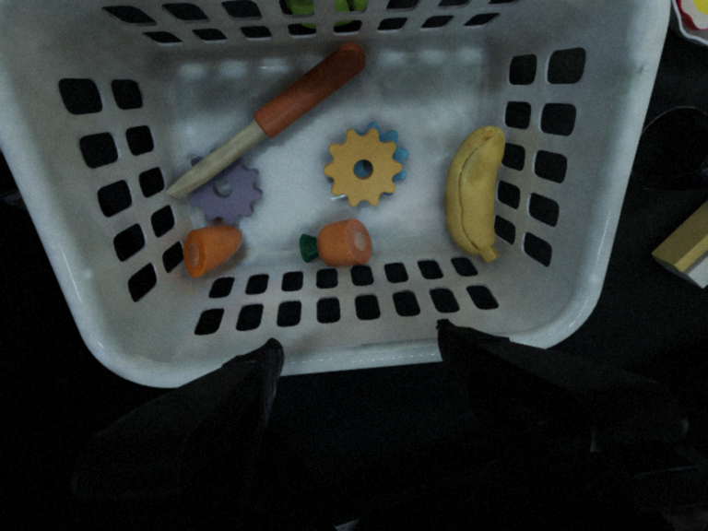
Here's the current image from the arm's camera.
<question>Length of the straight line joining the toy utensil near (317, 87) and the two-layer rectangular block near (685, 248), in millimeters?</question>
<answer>Straight line: 302 millimetres.</answer>
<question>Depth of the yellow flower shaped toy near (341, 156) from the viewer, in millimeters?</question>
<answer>Looks like 251 millimetres.</answer>
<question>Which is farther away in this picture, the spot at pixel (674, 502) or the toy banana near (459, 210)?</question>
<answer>The toy banana near (459, 210) is farther.</answer>
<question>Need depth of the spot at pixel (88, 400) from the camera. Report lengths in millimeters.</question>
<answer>Its depth is about 229 millimetres.</answer>
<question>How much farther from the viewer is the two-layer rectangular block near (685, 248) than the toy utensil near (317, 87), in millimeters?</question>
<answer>Depth difference is 65 millimetres.</answer>
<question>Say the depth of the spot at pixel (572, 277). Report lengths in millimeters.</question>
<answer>Close to 209 millimetres.</answer>
